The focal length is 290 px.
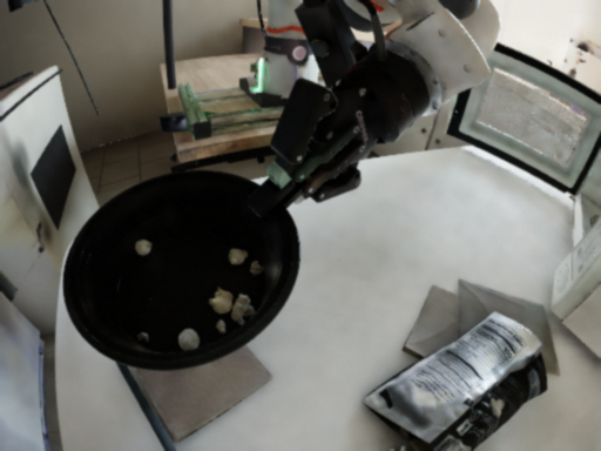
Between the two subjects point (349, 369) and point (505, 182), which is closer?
point (349, 369)

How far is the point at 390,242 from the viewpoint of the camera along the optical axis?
0.38 metres

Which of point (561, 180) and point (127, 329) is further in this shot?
point (561, 180)

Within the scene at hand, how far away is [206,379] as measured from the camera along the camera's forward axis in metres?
0.22

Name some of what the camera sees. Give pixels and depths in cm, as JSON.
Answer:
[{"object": "silver crumpled packet", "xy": [450, 390], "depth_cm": 18.7}, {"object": "power cable", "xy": [166, 438], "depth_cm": 14.9}]

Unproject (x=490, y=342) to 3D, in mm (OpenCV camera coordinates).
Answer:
(187, 115, 222)

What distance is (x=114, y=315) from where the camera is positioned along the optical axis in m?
0.18

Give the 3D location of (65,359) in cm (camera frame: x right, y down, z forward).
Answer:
(-24.6, 14.1, 20.3)

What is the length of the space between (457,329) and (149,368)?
30.3 cm

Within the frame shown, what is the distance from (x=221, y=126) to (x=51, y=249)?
0.74 metres

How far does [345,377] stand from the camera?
23.8 centimetres

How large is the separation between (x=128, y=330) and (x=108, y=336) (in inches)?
2.05

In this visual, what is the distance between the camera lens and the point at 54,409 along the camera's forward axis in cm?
62.9

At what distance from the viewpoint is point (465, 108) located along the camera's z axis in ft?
1.98

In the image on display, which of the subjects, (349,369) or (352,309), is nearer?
(349,369)

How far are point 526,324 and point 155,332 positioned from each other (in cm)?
41.8

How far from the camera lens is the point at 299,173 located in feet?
0.69

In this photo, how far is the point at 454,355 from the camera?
222mm
